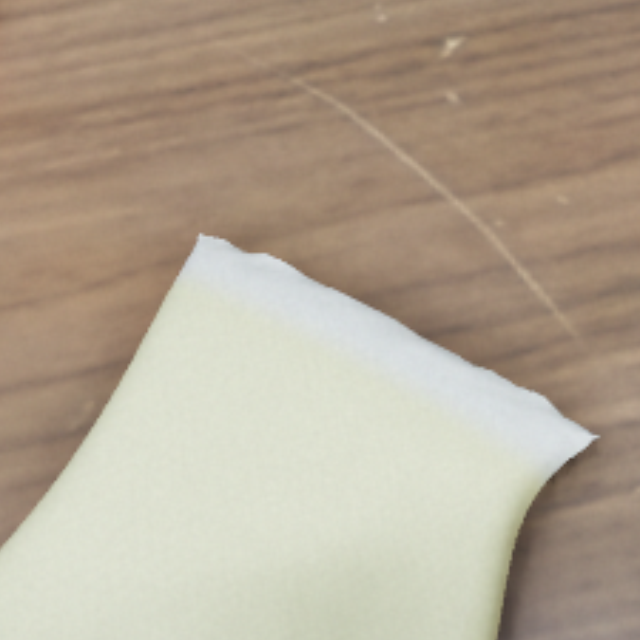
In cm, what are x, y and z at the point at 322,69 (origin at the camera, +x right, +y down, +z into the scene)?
(0.0, -5.0, 24.4)

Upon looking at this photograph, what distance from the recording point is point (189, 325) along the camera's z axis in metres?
0.209

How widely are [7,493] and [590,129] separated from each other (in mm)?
125

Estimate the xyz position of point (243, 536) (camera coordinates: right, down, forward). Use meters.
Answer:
(-0.011, 0.033, 0.194)

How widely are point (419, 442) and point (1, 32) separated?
0.412 ft

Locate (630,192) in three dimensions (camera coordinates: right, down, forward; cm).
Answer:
(5.9, -2.4, 22.9)

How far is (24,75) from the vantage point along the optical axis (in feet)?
0.817

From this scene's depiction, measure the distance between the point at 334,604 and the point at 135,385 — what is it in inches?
1.88

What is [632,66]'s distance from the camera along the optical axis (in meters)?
0.239

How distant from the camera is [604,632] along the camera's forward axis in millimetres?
201

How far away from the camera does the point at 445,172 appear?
23.4 centimetres

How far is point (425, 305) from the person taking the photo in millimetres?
224

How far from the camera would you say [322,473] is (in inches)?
7.76

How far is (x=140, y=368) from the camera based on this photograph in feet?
0.678

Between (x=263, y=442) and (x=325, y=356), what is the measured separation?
0.017 meters

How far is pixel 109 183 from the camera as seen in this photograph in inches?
9.39

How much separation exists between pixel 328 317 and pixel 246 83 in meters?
0.060
